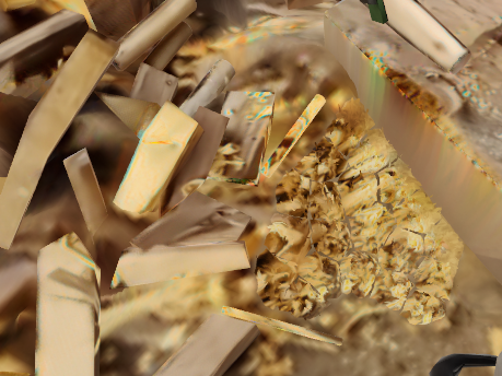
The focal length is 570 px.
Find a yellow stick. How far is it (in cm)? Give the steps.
Pixel: (314, 109)
Opposite edges: (264, 174), (322, 96)
Apparent span = √((322 − 264)² + (174 − 96)²) = 97 px
Actual span ≈ 12.9 cm
Depth = focal length × actual span / apparent span = 570 × 12.9 / 97 = 75.8 cm
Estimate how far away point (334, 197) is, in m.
0.754
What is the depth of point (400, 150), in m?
0.768
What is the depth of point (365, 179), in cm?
74.9
